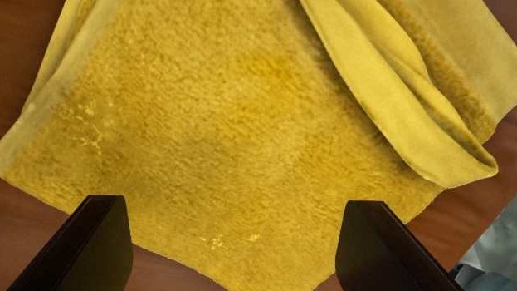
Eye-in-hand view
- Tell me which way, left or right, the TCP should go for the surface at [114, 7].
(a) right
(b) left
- b
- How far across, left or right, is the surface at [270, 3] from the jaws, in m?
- 0.013 m right
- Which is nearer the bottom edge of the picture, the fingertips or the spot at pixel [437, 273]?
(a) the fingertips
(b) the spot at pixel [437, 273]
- b
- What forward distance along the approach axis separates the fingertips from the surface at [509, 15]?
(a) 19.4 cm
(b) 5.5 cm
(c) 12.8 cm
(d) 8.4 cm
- d
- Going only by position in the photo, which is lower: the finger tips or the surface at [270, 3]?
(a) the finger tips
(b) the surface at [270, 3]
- a
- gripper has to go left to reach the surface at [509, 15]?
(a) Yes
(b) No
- b
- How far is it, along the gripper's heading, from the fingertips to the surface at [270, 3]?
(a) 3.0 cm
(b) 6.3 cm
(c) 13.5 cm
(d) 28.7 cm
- b
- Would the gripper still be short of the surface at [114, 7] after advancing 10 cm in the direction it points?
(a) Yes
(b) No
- b
